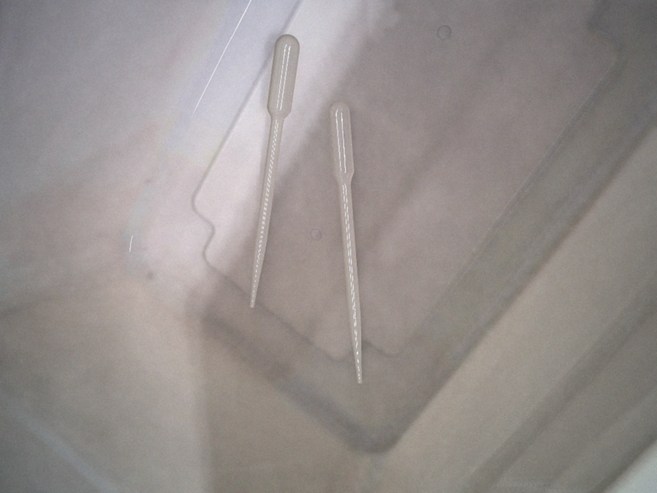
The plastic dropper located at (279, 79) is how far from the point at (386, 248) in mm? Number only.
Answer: 95
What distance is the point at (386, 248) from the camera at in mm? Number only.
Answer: 295
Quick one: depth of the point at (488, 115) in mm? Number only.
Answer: 268
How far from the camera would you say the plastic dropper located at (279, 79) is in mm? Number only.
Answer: 283
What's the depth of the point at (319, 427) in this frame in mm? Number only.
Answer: 315
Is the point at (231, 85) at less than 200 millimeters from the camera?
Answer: No.
